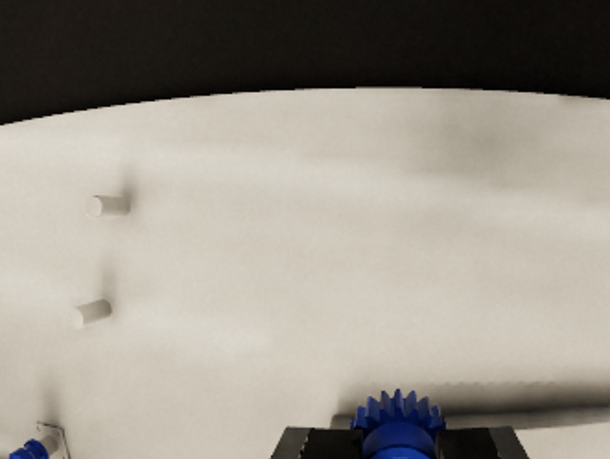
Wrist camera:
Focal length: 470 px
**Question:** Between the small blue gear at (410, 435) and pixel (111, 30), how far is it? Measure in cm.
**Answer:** 18.7 cm

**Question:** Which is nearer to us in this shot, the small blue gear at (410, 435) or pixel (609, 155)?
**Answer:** the small blue gear at (410, 435)

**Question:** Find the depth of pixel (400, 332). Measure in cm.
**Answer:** 15.0 cm

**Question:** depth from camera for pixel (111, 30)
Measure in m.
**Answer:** 0.178 m

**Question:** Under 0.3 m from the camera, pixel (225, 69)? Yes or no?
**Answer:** yes

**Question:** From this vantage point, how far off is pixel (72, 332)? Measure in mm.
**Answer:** 176 mm

